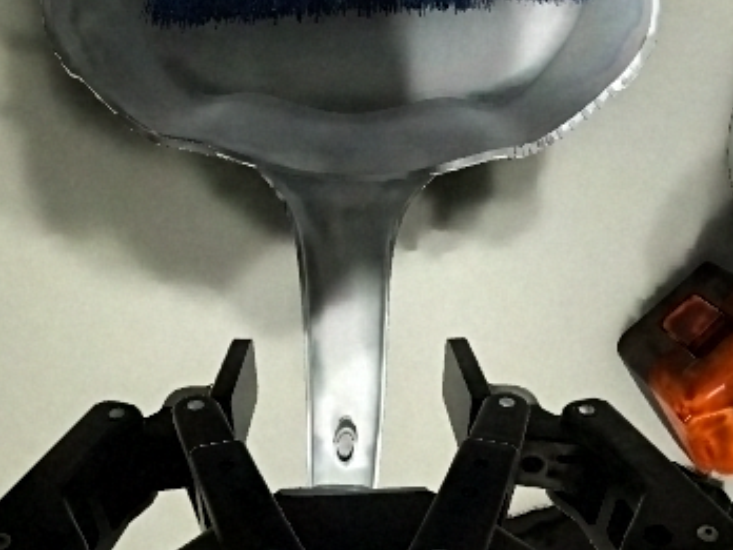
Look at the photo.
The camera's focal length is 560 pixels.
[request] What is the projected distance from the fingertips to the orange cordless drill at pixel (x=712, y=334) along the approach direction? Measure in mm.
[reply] The gripper's remaining advance to be level with the orange cordless drill at pixel (x=712, y=334) is 37mm.
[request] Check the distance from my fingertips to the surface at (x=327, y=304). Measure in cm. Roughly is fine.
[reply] From the end effector fingertips to the surface at (x=327, y=304) it is 3cm.
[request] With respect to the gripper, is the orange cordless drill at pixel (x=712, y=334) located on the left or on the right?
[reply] To bring the tool in line with the orange cordless drill at pixel (x=712, y=334), nudge it right.
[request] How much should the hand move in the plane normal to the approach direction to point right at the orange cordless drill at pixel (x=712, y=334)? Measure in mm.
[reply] The sideways and vertical offset from the gripper's axis to the orange cordless drill at pixel (x=712, y=334) is 170mm right and 19mm down.
